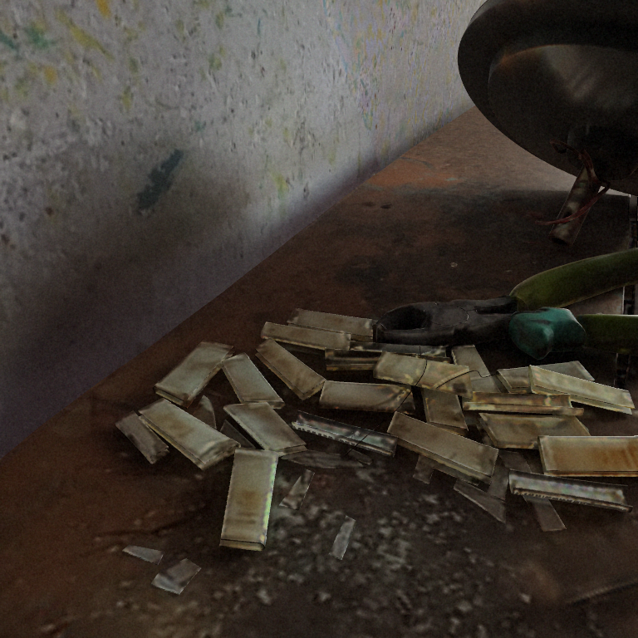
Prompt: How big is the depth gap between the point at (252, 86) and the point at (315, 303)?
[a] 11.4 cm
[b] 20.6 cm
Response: [a] 11.4 cm

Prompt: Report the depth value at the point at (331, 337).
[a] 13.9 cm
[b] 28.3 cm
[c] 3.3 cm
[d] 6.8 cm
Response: [b] 28.3 cm

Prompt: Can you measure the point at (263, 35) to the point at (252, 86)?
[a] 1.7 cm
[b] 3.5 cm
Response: [b] 3.5 cm

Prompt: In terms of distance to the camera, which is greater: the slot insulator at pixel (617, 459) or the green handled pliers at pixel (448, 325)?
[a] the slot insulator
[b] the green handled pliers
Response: [b] the green handled pliers

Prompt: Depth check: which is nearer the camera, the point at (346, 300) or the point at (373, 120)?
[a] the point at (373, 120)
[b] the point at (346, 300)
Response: [b] the point at (346, 300)

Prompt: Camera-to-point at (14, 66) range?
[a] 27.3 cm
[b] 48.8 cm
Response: [a] 27.3 cm

